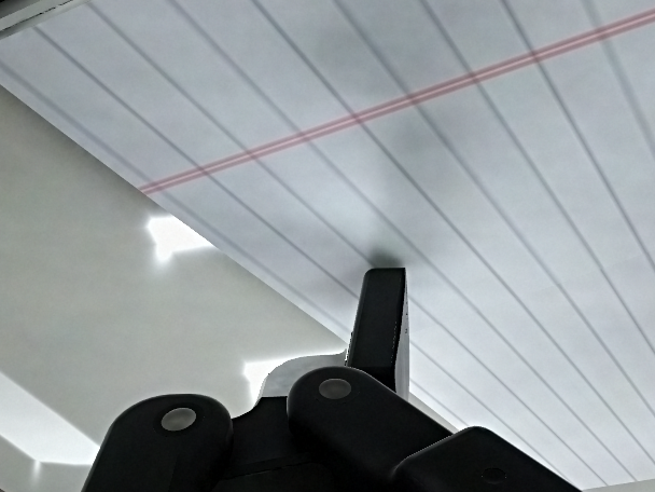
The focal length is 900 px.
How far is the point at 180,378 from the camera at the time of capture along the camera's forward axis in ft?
0.713

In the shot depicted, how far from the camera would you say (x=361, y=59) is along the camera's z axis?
0.113 metres

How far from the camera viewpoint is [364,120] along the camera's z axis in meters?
0.123

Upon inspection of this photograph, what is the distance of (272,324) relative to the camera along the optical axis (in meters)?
0.193

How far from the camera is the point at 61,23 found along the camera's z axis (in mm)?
111

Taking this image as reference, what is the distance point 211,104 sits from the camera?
0.122m

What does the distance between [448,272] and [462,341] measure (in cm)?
2.9

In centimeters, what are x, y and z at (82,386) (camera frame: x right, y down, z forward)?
(-5.7, 3.3, 22.2)

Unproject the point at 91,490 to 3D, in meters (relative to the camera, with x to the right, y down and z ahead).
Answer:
(-0.025, 0.026, 0.102)

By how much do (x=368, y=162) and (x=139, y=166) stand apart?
3.3 centimetres

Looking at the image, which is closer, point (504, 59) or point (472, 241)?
point (504, 59)

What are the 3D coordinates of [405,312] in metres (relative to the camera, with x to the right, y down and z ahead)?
(0.013, 0.011, 0.145)

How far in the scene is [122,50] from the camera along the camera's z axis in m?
0.114

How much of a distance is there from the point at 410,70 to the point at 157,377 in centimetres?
12.6

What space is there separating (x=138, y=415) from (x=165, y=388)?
11.0 cm

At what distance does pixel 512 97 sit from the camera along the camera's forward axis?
117 millimetres

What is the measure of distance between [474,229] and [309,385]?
0.044 m

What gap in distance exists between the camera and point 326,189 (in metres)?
0.138

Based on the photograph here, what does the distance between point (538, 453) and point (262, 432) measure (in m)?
0.139
